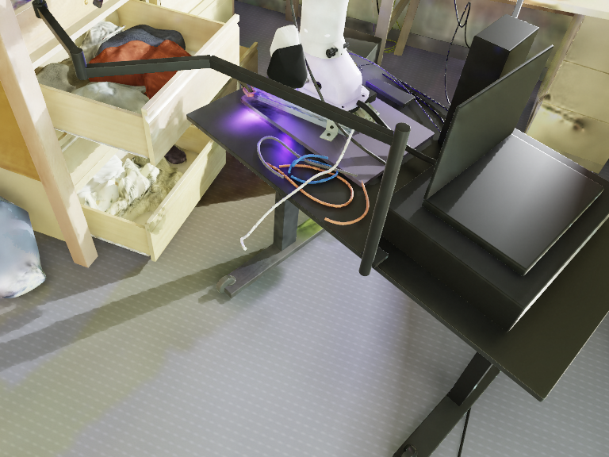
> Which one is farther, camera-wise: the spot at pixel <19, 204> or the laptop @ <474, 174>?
the spot at pixel <19, 204>
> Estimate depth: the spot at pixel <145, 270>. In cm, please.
196 cm
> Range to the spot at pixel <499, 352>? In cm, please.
101 cm
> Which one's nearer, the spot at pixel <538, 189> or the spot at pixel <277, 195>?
the spot at pixel <538, 189>
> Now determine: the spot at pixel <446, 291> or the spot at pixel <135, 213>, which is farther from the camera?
the spot at pixel <135, 213>
